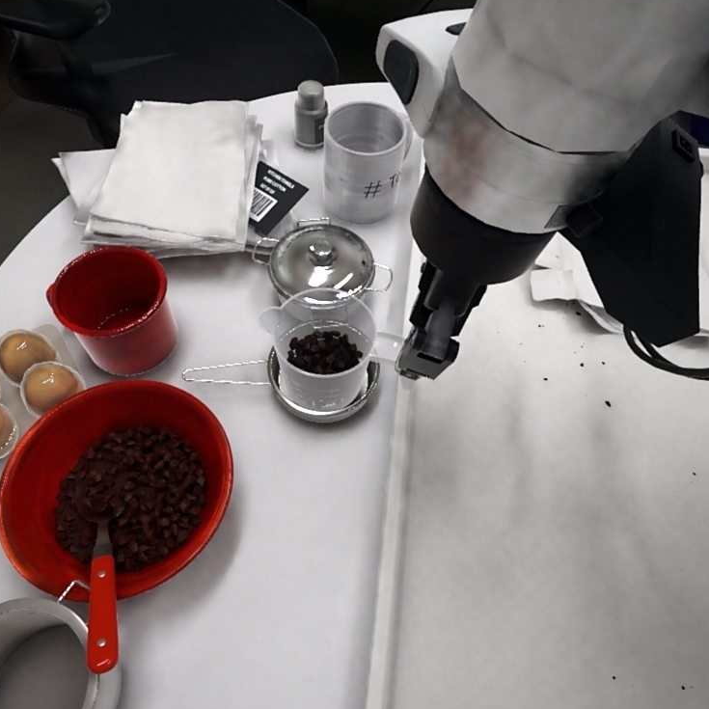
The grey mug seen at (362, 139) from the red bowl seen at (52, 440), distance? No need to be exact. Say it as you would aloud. forty-two centimetres
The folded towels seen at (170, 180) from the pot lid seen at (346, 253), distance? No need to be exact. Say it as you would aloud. eighteen centimetres
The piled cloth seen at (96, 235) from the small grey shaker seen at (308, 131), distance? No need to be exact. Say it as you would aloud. twenty-seven centimetres
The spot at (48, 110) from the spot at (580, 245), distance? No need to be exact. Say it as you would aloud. one hundred ninety-five centimetres
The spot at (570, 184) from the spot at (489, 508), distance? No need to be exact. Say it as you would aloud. thirty-one centimetres
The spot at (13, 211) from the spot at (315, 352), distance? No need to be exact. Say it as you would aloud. one hundred forty-three centimetres
